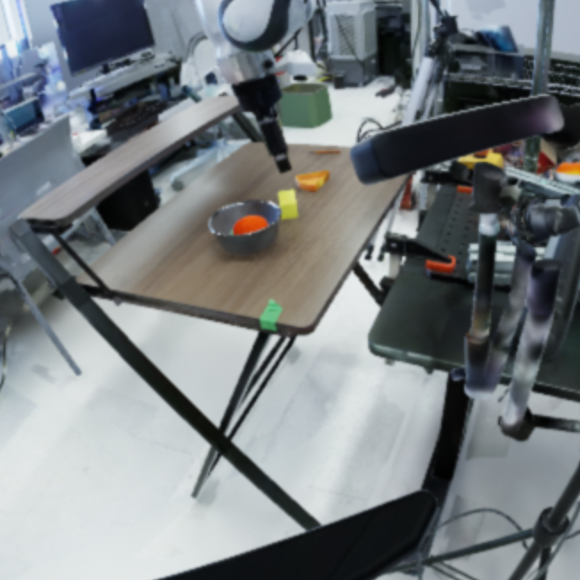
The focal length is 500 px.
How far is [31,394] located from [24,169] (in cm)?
80.0

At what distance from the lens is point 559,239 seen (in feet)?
1.884

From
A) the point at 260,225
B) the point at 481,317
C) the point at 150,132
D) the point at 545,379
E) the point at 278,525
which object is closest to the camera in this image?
the point at 481,317

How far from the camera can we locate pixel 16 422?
153.0cm

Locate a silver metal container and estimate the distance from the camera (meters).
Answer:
(221,225), 0.827 meters

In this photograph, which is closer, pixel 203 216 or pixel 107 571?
pixel 203 216

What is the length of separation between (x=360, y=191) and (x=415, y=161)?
25.41 inches

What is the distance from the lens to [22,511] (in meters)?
1.228

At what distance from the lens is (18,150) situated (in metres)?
1.358

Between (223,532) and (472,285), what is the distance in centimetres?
88.0

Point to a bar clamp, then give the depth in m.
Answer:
[392,246], 0.687 m

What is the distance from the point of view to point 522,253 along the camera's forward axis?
1.194 ft

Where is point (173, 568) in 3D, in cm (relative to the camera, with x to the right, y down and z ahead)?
(-29.9, 66.7, 105.3)

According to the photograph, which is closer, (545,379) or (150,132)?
(545,379)

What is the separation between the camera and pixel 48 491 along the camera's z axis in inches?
50.35

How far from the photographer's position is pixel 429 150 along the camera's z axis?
0.298m

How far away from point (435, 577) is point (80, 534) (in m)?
0.932

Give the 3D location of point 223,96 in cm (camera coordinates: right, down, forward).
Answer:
(-17.1, -48.7, 118.2)

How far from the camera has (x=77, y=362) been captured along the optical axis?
5.717 feet
